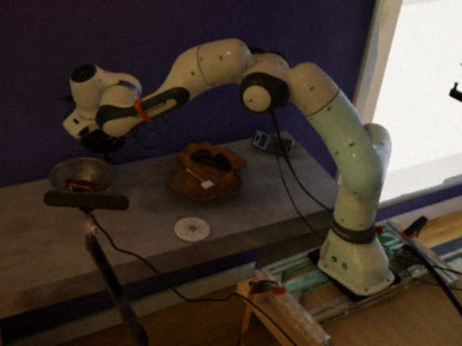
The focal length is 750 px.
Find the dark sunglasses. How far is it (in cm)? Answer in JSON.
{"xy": [198, 154], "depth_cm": 245.4}
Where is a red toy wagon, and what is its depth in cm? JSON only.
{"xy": [72, 187], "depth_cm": 223.0}
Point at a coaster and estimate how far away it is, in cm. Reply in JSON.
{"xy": [192, 227], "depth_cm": 222.4}
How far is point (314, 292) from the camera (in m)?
2.043
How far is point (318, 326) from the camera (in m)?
1.892
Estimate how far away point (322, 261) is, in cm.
206.0
